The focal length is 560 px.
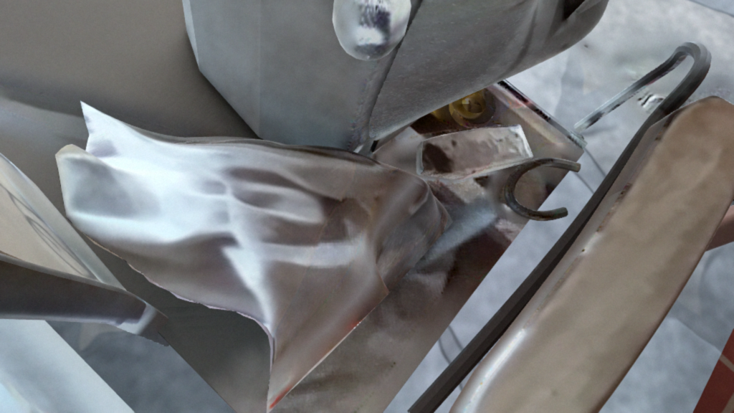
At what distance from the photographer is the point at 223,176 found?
399 millimetres

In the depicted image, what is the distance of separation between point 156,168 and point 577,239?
287mm

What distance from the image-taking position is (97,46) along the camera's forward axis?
573 millimetres

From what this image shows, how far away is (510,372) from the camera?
279 mm

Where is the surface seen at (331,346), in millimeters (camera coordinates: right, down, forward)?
(-25, 100, 402)

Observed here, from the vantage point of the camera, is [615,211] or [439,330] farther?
[439,330]

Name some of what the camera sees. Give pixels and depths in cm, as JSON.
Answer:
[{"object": "plastic bag", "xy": [280, 266], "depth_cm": 37.3}]

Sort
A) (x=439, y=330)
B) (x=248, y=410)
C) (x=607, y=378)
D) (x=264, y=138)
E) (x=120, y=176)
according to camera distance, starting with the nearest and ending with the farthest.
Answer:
(x=607, y=378) < (x=120, y=176) < (x=248, y=410) < (x=439, y=330) < (x=264, y=138)

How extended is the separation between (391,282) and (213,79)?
0.267m

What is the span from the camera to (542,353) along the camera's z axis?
0.930 ft

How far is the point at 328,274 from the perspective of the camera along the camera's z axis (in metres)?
0.390

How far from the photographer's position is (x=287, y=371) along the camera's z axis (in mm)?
391

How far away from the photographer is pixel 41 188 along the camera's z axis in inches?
20.19

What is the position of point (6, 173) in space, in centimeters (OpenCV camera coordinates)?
(-23.5, -2.1, 36.8)

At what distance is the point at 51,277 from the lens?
0.225 meters

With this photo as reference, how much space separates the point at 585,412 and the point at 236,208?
0.816 feet

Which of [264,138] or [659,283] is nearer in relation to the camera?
[659,283]

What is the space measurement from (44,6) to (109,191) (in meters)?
0.340
